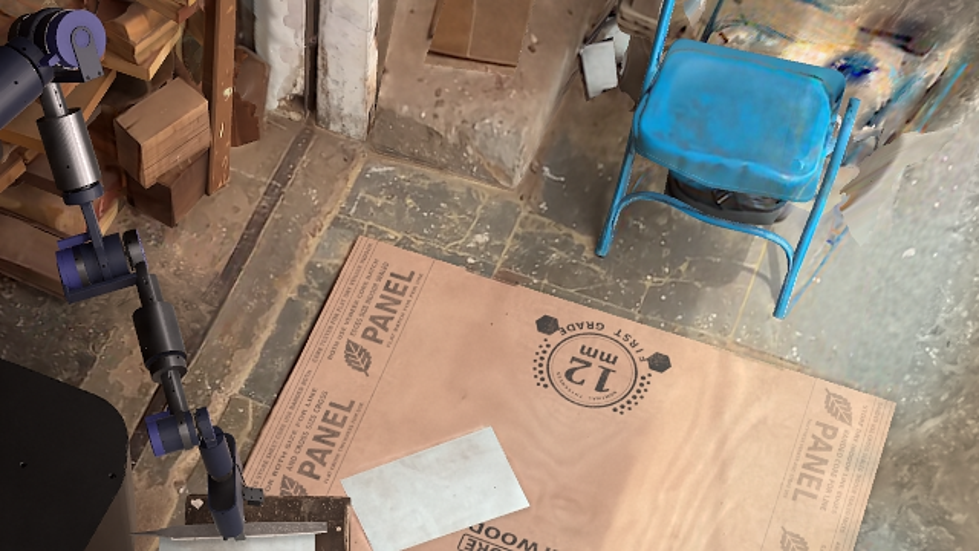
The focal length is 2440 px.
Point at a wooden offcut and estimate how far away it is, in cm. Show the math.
Location: (146, 155)
Edge pixels: (119, 161), (207, 101)
Apparent span = √((207 − 119)² + (161 − 101)²) = 107 px
Physical span ≈ 23.6 cm
Depth = focal length × physical span ÷ apparent span = 2440 × 23.6 ÷ 107 = 538.2 cm
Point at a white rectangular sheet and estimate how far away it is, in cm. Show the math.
Location: (403, 516)
Edge pixels: (358, 520), (510, 465)
Apparent span = √((510 − 358)² + (520 − 465)²) = 162 px
Physical span ≈ 33.2 cm
Depth = focal length × physical span ÷ apparent span = 2440 × 33.2 ÷ 162 = 500.0 cm
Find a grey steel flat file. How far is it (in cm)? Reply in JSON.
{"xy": [279, 527], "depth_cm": 424.4}
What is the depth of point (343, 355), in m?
5.079
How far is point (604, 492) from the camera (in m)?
4.921
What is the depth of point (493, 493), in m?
4.898
